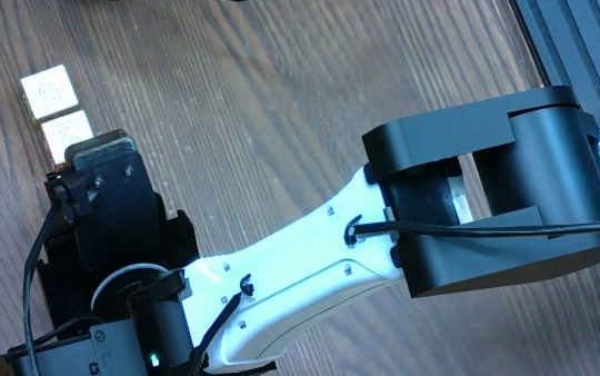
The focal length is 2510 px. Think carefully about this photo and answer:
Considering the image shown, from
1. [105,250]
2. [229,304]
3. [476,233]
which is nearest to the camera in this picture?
[476,233]

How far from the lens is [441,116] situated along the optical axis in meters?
1.299

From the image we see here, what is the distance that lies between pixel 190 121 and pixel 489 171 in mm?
420

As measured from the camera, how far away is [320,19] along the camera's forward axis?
5.673 ft

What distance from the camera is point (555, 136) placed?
131.3 cm

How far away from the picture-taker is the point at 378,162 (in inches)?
51.11

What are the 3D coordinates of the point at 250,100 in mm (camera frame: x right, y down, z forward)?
(-34, -59, 1710)

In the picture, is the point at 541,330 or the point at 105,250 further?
the point at 541,330

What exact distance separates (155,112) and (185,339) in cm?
29.9

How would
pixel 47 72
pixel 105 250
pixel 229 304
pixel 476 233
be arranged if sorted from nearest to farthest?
pixel 476 233
pixel 229 304
pixel 105 250
pixel 47 72

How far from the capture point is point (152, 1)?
1.722m

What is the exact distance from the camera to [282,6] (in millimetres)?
1729

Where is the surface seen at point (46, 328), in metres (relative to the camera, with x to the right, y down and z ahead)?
(-0.168, 0.093, 1.658)

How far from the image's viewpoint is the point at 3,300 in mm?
1661

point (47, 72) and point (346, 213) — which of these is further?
point (47, 72)

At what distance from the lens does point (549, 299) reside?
5.554 feet

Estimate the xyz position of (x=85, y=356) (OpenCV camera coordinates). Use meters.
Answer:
(-0.127, 0.100, 1.485)

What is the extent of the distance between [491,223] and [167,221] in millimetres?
349

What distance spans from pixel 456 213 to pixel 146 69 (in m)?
0.437

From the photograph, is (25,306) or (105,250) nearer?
(25,306)

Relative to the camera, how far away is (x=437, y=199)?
1.321 meters

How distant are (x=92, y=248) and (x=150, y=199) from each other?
1.86 inches
